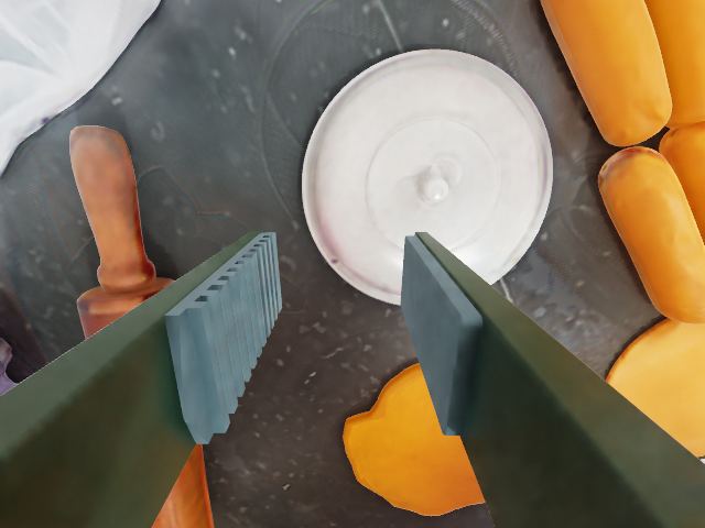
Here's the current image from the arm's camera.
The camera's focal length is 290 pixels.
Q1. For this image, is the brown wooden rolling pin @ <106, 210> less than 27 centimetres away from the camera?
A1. yes

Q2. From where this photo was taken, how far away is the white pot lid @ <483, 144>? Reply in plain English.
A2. Around 16.6 centimetres.

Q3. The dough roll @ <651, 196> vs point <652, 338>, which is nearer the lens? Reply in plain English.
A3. It's the dough roll @ <651, 196>.

